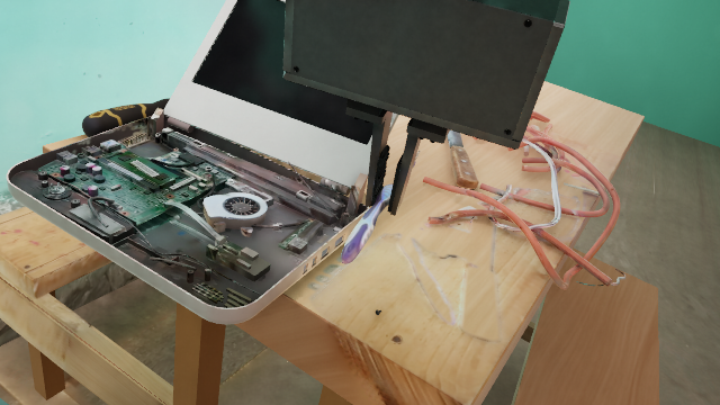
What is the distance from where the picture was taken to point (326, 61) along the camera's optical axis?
36.7cm

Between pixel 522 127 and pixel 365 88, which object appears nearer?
pixel 522 127

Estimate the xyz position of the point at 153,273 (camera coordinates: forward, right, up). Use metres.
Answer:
(0.421, -0.154, -0.053)

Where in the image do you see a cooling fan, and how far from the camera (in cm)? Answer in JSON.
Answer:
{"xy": [227, 215], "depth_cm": 50.9}

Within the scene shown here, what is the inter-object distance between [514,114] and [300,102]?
0.300 meters

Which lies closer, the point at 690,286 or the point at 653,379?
the point at 653,379

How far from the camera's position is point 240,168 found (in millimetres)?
583

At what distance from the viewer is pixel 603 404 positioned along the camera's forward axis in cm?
88.4

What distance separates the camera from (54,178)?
0.507 meters

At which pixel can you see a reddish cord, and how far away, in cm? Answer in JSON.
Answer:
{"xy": [591, 270], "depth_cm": 57.6}

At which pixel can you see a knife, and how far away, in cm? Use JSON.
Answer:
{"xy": [464, 180], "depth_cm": 67.4}

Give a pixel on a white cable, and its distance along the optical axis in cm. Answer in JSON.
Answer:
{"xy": [558, 206], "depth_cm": 63.9}

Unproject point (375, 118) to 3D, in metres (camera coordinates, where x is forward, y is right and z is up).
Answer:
(0.383, 0.010, 0.057)

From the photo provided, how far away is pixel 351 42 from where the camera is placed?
1.157 ft

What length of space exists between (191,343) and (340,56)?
425mm

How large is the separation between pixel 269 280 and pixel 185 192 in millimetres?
133

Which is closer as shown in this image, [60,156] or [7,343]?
[60,156]

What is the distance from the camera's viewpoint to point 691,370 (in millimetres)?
1629

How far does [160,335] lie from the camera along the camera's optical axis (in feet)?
4.385

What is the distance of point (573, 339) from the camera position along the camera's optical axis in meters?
1.004

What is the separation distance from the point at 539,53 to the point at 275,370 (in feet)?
3.773
